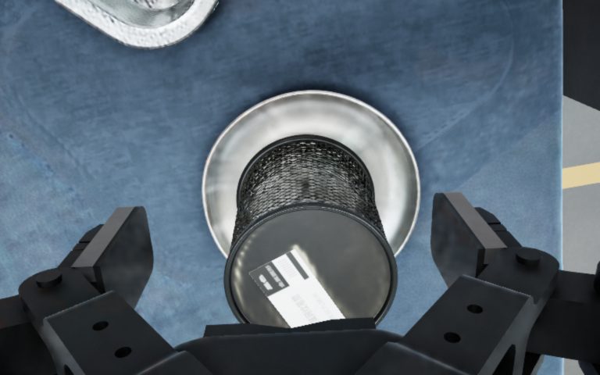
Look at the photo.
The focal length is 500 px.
<question>does the tool need to go right to center on the point at column 342, row 151</question>
<answer>Yes.</answer>
<question>The point at column 15, row 238 right of the gripper?</question>
<answer>No.</answer>
<question>From the camera's perspective on the wrist, up or down to point at the black mesh pen cup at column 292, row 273?</question>
<answer>down</answer>
<question>Fingertips: closer than 3.6 in to the point at column 247, row 83?</question>
<answer>No.</answer>
<question>In the gripper's own frame, where vertically is the point at column 15, row 238 compared with the gripper's line of pointing? (Unit: inches) Number only. Positive means up.</question>
<answer>-3.5</answer>
